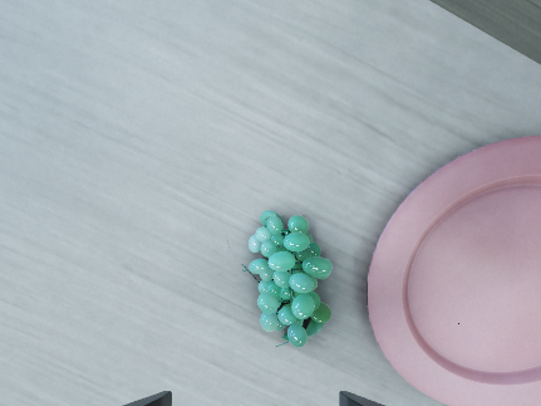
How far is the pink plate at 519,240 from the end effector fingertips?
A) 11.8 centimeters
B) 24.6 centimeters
B

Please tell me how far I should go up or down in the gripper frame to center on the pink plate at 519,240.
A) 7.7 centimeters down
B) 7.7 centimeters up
B

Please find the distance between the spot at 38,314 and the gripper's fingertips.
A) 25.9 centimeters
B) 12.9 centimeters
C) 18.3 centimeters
A

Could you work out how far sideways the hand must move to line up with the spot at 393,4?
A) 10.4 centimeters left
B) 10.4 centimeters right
B

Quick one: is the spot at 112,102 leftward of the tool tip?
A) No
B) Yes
B

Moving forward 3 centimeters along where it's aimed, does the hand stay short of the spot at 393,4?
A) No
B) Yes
B

